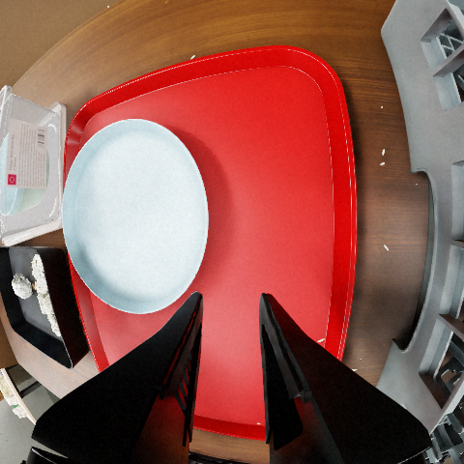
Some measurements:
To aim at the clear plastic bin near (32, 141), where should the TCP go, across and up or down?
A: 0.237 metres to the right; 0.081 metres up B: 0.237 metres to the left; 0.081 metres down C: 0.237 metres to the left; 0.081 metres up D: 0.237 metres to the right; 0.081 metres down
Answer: C
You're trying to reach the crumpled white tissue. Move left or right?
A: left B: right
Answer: A
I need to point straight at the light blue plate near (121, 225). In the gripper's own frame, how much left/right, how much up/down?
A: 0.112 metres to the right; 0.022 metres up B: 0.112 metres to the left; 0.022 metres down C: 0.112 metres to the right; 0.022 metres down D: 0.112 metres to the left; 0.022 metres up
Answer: B
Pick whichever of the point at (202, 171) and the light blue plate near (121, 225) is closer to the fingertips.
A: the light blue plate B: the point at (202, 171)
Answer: B
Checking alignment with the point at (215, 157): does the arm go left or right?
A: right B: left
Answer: B
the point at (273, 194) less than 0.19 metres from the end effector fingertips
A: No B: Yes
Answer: B
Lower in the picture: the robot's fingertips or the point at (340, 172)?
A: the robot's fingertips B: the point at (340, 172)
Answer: A
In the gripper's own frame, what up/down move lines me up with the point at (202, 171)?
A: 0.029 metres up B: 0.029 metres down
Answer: A
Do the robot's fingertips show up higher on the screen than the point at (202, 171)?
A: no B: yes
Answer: A
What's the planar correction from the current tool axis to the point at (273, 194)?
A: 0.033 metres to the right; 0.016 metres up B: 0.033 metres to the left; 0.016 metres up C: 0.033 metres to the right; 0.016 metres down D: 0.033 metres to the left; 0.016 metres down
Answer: A
